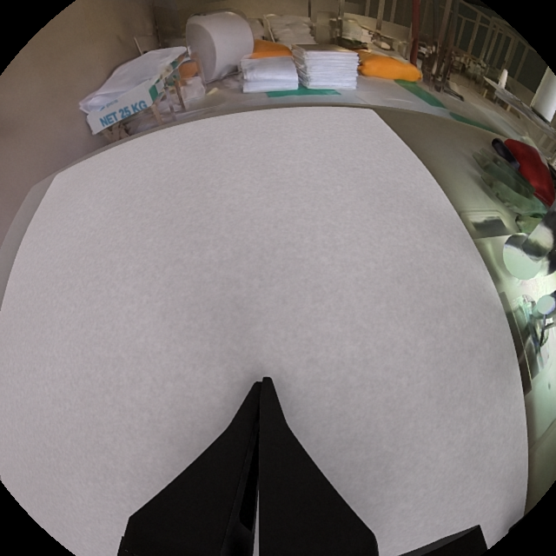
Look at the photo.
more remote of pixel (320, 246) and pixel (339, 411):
pixel (320, 246)
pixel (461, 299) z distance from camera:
11.1cm
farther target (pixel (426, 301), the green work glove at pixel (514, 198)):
the green work glove at pixel (514, 198)
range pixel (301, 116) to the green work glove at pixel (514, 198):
24.3cm
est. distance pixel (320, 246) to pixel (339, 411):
8.6cm
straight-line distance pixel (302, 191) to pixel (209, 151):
9.5cm
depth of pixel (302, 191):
15.1cm
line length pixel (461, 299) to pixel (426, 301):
2.8cm
